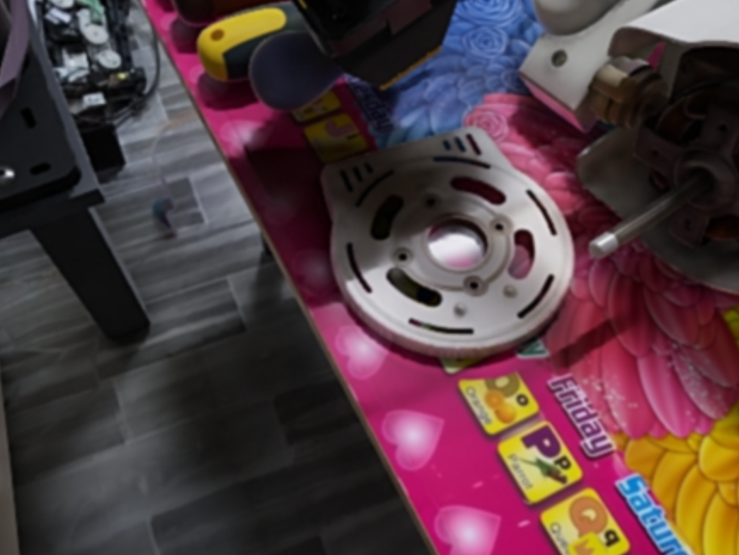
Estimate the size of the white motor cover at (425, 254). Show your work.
True size ~ 12.0 cm
Endpoints: (335, 278), (565, 218)
Size in pixels = sqrt((565 - 335)**2 + (278 - 218)**2) = 238 px
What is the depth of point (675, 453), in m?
0.292
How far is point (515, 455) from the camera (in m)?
0.291
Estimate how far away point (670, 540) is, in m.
0.276
